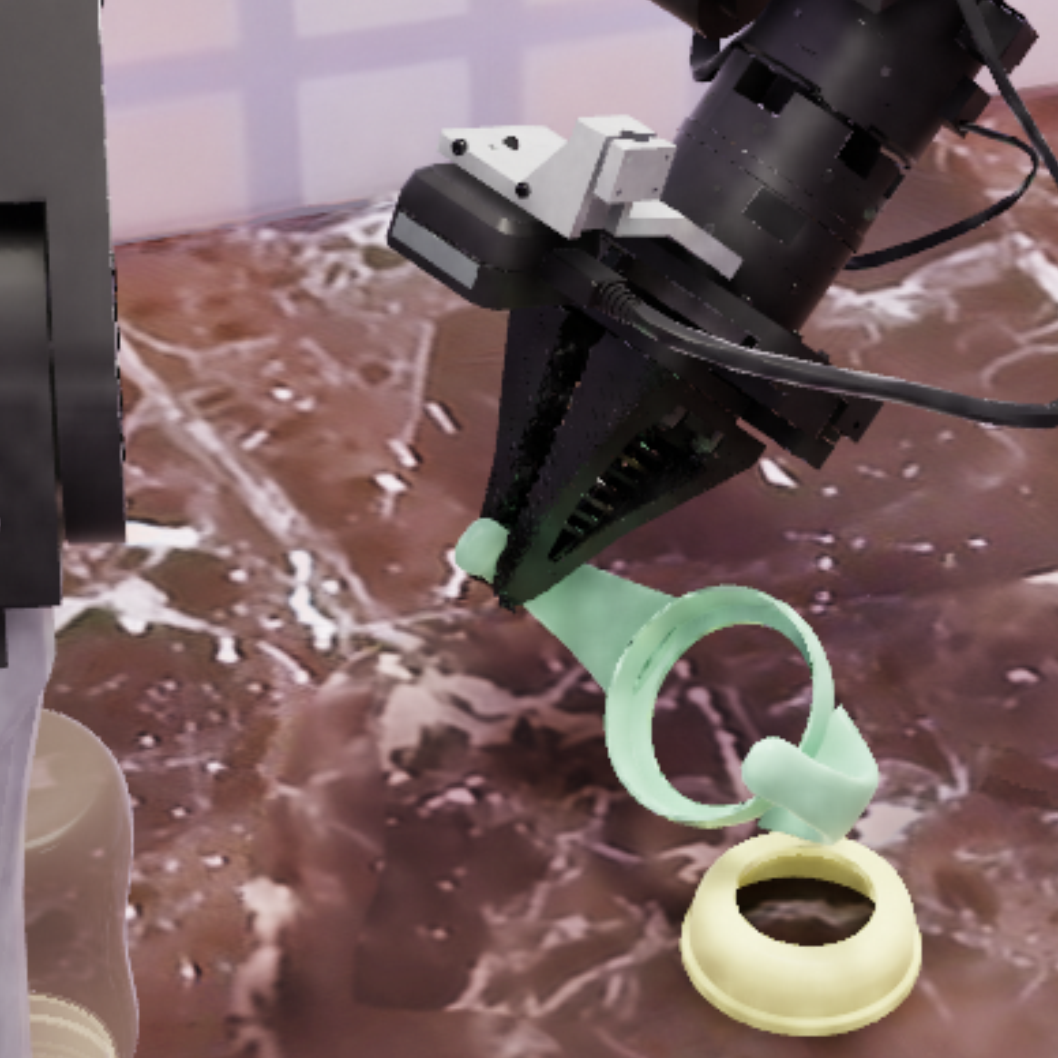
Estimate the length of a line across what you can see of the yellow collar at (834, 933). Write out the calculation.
Real size ≈ 6.3 cm
Edge pixels: (682, 933), (918, 933)
Size in the image = 918 - 682 = 236 px
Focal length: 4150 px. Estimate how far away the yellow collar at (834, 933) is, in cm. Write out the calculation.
Distance = focal length · real size / size in the image = 4150 · 6.3 / 236 = 110.8 cm
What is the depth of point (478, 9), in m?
1.358
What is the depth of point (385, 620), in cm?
121.0
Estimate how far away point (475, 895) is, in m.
1.122
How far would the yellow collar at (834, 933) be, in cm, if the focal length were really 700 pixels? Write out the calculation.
Distance = focal length · real size / size in the image = 700 · 6.3 / 236 = 18.7 cm
